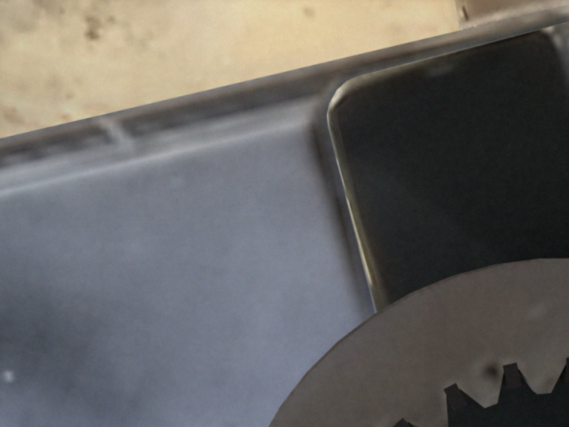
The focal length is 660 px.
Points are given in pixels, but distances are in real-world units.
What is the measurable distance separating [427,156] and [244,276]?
0.213 ft

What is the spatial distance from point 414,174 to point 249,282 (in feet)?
0.192

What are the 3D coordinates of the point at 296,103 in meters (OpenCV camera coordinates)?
(0.004, -0.033, 0.197)

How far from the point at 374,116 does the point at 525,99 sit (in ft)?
0.142

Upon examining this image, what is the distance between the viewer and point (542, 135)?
188 mm

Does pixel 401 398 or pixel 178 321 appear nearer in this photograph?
pixel 401 398

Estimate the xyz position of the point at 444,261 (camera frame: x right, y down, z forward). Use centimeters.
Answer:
(4.6, 1.4, 19.0)

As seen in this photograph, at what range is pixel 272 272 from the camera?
0.200 metres

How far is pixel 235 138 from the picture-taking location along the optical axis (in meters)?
0.197

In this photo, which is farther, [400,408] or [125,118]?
[125,118]

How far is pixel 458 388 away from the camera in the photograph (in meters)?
0.094

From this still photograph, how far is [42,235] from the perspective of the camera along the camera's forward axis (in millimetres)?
198

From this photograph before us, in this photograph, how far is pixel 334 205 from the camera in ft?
0.653

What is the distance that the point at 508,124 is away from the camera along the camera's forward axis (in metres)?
0.188

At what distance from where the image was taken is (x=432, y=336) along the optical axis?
0.093 m

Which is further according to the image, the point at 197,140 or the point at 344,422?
the point at 197,140

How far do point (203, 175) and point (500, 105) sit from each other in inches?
3.47

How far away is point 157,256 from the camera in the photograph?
0.199 m

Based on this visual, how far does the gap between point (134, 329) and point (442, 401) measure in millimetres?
127

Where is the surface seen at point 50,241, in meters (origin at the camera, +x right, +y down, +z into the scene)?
(-0.070, 0.008, 0.199)
